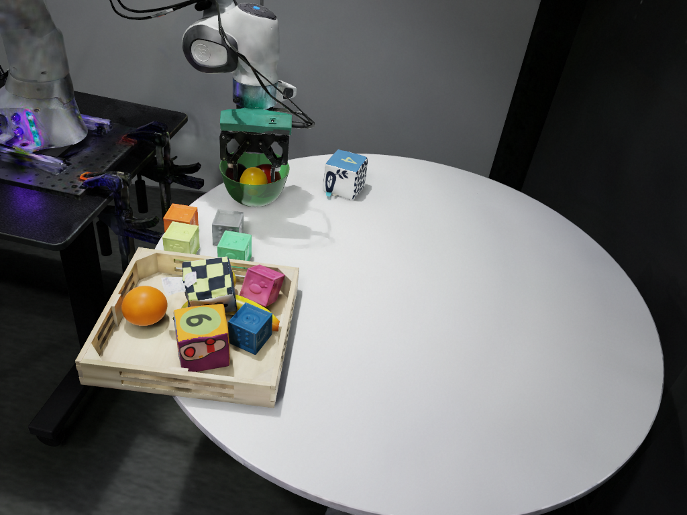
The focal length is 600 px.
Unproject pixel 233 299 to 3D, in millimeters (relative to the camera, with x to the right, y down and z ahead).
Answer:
(-181, 69, 990)

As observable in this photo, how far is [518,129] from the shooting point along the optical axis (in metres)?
2.423

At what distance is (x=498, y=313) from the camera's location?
115.6 centimetres

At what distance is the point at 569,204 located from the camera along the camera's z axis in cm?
203.0

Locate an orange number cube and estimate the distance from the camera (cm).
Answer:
(198,334), 92.0 cm

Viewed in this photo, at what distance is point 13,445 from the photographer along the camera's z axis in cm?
162.8

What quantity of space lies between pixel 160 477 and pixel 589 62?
6.071 feet

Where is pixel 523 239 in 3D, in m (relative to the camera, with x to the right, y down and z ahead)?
(0.409, -0.040, 1.359)

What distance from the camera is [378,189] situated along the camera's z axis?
1.459m

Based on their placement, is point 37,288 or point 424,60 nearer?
point 37,288

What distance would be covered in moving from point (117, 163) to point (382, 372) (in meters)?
0.764

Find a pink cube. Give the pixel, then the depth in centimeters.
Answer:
(264,281), 105.5 centimeters

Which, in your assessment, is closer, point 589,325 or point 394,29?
point 589,325

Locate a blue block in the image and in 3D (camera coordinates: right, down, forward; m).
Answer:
(244, 326), at (-0.162, 0.113, 0.983)

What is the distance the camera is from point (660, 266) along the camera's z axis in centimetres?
142.2

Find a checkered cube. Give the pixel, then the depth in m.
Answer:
(201,275), 0.978 m

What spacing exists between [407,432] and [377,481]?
99 millimetres

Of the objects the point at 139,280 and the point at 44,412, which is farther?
the point at 44,412

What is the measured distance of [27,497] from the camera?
152.2 centimetres

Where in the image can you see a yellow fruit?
(257,174)

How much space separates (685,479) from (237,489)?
1.058 m

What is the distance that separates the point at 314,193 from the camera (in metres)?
1.415
